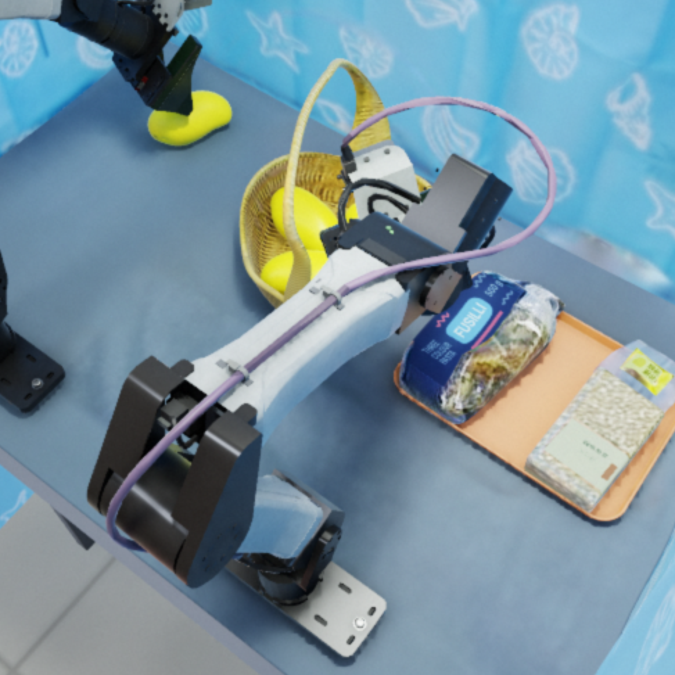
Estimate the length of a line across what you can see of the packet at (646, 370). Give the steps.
True span: about 5.1 cm
Edges: (628, 357), (665, 385)
Apparent span = sqrt((665 - 628)^2 + (385 - 357)^2) = 46 px
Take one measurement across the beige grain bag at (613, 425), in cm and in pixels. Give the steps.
True span: about 8.7 cm
Edges: (575, 396), (641, 447)
Apparent span = sqrt((641 - 575)^2 + (447 - 396)^2) = 83 px
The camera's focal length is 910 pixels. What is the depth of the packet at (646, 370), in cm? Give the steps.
Depth = focal length * true span / apparent span = 910 * 5.1 / 46 = 100.9 cm
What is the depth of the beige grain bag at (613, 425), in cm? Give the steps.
Depth = focal length * true span / apparent span = 910 * 8.7 / 83 = 95.4 cm
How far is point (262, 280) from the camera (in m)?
1.061
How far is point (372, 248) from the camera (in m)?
0.665
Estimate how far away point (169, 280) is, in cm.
115.7
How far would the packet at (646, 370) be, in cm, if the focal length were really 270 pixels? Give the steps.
Depth = focal length * true span / apparent span = 270 * 5.1 / 46 = 29.9 cm
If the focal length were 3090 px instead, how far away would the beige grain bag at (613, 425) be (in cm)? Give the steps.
Depth = focal length * true span / apparent span = 3090 * 8.7 / 83 = 323.9 cm
